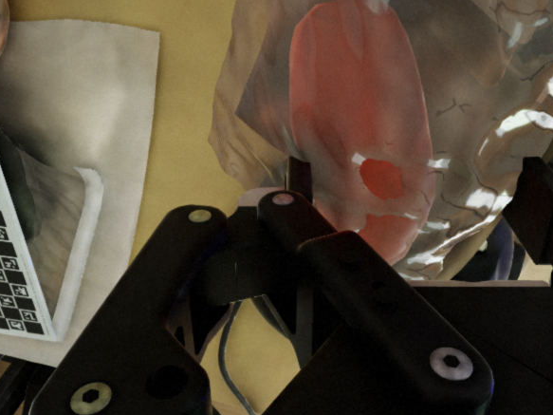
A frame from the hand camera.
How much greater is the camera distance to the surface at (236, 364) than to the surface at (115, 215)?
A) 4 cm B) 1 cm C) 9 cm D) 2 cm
C
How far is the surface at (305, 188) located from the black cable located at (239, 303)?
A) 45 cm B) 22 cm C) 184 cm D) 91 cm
A
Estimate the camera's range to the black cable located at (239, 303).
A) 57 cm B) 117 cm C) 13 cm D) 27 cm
A
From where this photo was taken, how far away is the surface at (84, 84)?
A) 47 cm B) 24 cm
A
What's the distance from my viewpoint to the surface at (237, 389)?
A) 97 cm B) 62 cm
B
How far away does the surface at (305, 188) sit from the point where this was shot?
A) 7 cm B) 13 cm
B
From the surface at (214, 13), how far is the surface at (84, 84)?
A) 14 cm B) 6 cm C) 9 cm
A
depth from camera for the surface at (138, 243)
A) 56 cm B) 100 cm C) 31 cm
A
